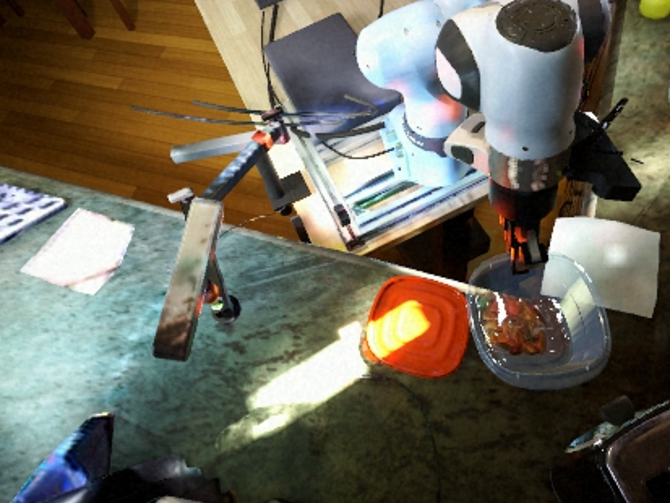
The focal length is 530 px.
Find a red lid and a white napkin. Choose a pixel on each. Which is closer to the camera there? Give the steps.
Red lid: pixel (435, 325), depth ≈ 85.1 cm
White napkin: pixel (73, 262), depth ≈ 105.1 cm
Compare the depths: 85.1 < 105.1
Closer: red lid
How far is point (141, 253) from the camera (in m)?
1.033
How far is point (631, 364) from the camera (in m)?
0.771
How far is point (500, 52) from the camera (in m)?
0.470
